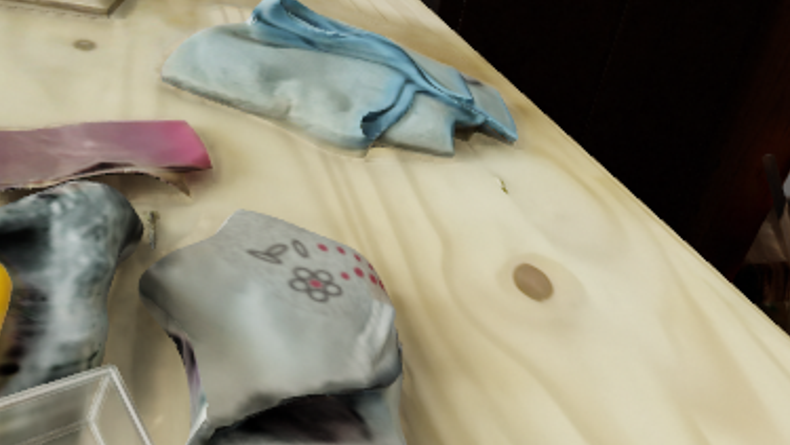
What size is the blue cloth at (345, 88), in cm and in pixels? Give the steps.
Physical span ≈ 16.4 cm
Endpoints: (202, 29), (469, 140)
Apparent span = √((469 − 202)² + (140 − 29)²) = 289 px
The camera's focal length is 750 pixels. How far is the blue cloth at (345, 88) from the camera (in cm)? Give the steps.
Depth = focal length × physical span / apparent span = 750 × 16.4 / 289 = 42.6 cm
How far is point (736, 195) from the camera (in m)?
1.622
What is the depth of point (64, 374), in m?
0.194
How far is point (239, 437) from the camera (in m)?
0.186
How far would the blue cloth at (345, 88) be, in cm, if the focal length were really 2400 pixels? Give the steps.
Depth = focal length × physical span / apparent span = 2400 × 16.4 / 289 = 136.2 cm
